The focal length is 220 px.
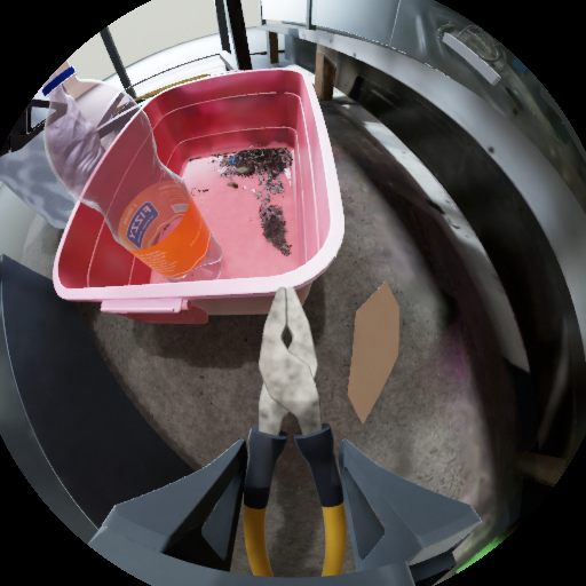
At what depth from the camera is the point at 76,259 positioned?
19.5cm

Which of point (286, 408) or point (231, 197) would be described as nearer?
point (286, 408)

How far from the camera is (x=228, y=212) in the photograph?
1.385 feet

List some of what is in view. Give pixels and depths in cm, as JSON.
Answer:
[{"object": "clear plastic bottle", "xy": [125, 187], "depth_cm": 13.5}, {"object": "yellow handled pliers", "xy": [278, 398], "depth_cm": 9.4}]

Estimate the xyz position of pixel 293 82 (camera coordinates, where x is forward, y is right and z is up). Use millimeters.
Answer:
(316, 1, 430)

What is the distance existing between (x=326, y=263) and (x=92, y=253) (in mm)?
320

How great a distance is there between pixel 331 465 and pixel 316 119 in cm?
32.1

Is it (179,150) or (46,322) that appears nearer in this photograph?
(46,322)

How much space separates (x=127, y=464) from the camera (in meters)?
0.163

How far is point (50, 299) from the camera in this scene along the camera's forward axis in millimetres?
248

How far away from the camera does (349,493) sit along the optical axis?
0.069 metres

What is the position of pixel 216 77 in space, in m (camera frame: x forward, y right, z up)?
(0.292, -0.159, 0.449)

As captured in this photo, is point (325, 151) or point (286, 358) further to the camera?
point (325, 151)

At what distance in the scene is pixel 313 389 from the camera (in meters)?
0.095

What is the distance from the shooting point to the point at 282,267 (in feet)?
1.264

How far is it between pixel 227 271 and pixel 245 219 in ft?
0.376

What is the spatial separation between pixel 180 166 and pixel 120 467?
62.1 cm

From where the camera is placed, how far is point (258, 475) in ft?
0.255
